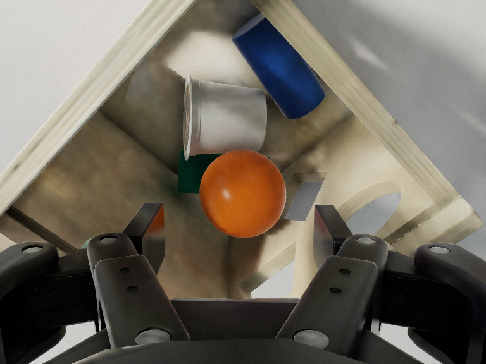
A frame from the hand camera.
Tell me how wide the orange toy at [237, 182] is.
About 4.8 centimetres.
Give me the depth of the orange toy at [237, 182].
About 23.2 centimetres.
